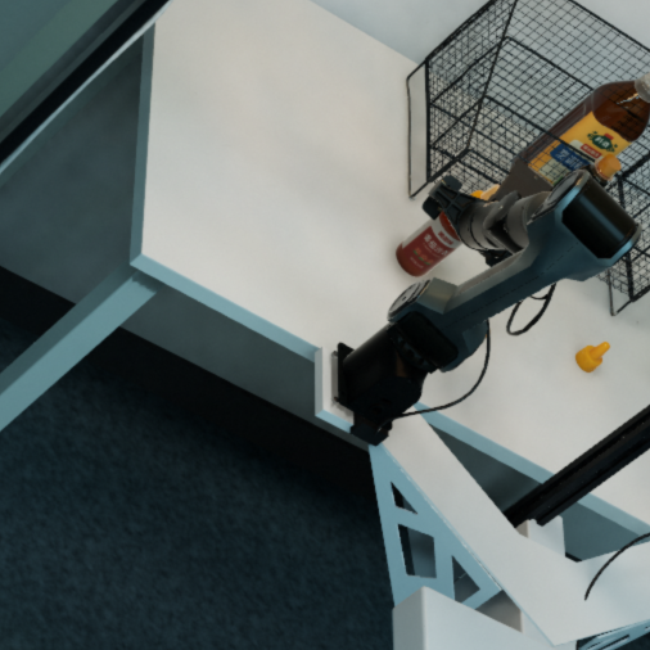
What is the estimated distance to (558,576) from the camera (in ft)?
12.114

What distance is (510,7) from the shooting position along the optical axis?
13.318ft

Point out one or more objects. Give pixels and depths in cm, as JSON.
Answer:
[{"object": "large brown seasoning bottle", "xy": [614, 113], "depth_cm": 393.5}]

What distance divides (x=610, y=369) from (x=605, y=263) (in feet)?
2.374

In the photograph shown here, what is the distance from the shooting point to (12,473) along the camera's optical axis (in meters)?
4.327

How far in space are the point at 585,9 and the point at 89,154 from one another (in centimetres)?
72.5

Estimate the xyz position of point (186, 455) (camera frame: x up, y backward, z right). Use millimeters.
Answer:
(-192, -4589, -204)

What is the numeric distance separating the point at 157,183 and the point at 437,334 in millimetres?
382

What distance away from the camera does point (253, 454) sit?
469.1cm

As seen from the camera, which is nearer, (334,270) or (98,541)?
(334,270)

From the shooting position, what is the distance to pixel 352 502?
478.3cm

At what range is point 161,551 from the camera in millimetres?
4439

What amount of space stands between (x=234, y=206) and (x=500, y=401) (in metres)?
0.424

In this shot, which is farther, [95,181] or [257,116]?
[95,181]

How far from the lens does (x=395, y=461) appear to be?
3612mm

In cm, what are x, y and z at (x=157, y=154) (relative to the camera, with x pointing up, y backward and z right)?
(20.0, -365.5, -19.7)

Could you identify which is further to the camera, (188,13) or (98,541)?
(98,541)

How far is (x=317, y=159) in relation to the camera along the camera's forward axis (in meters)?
3.863
